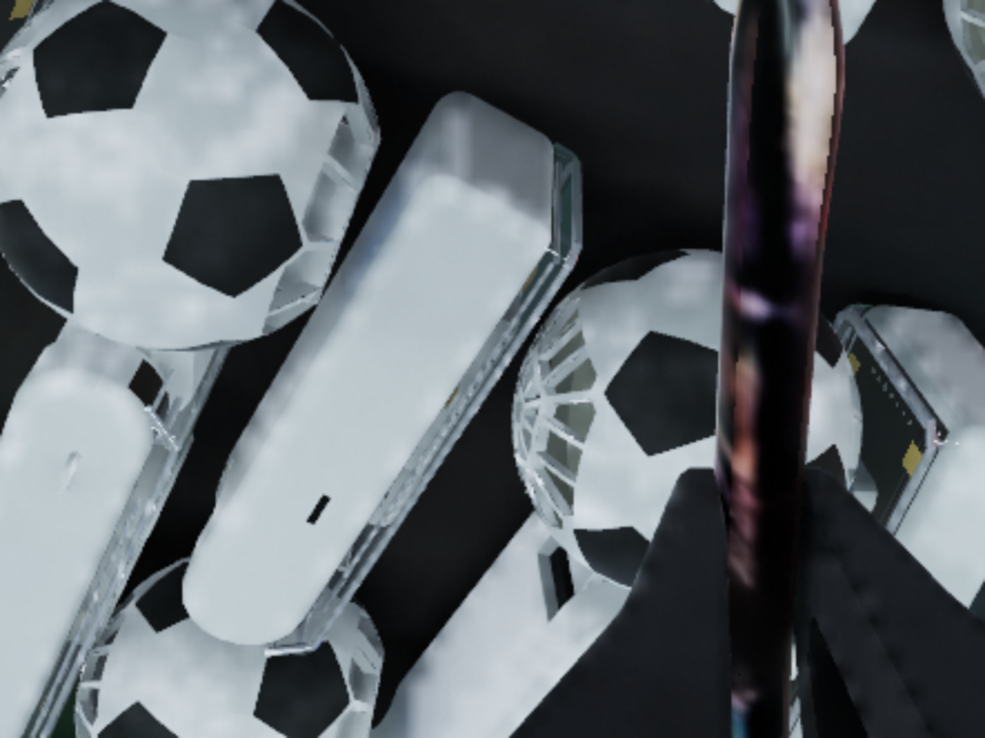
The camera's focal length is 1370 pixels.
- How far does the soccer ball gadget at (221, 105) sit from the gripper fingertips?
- around 10.8 cm
